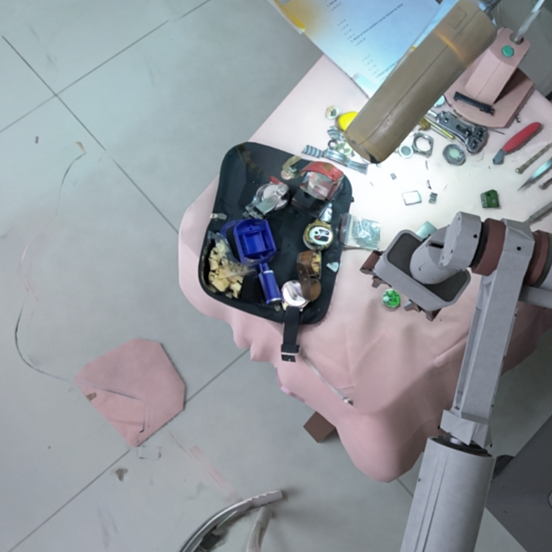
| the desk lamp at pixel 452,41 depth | 719 millimeters. |
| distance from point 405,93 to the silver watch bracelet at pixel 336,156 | 209 millimeters. |
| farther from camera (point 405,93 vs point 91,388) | Point 91,388. |
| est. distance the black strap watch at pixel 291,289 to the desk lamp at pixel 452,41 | 353 millimeters. |
